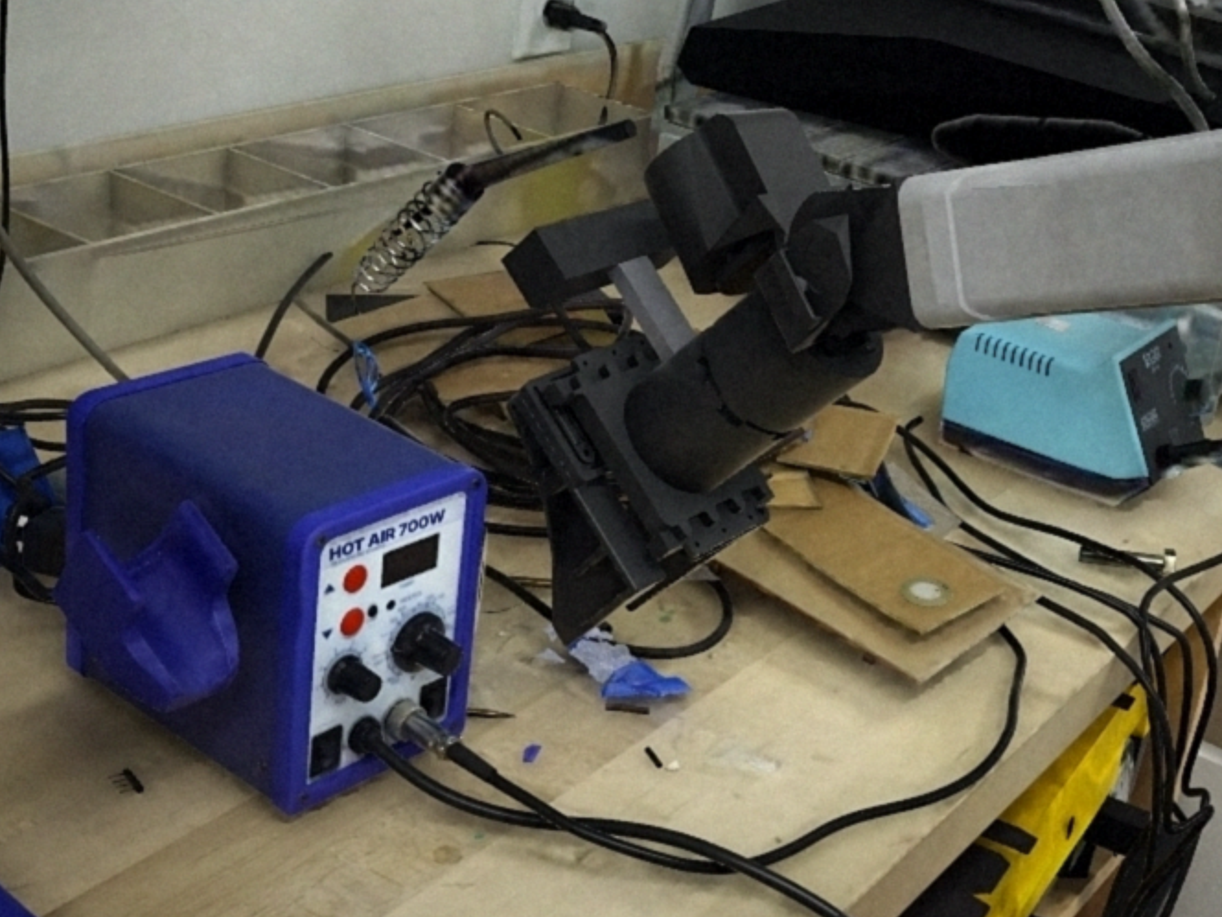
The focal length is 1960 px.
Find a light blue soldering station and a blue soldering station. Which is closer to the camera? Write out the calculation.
Light blue soldering station: at (1112, 420), depth ≈ 120.8 cm
Blue soldering station: at (242, 604), depth ≈ 78.7 cm
Compare the depths: 78.7 < 120.8
Closer to the camera: blue soldering station
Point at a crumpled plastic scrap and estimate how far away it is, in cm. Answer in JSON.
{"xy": [593, 654], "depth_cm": 94.9}
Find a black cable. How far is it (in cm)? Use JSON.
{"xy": [1020, 674], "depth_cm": 100.4}
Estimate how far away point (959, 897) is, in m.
1.083
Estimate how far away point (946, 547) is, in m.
1.056
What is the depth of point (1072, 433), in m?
1.223
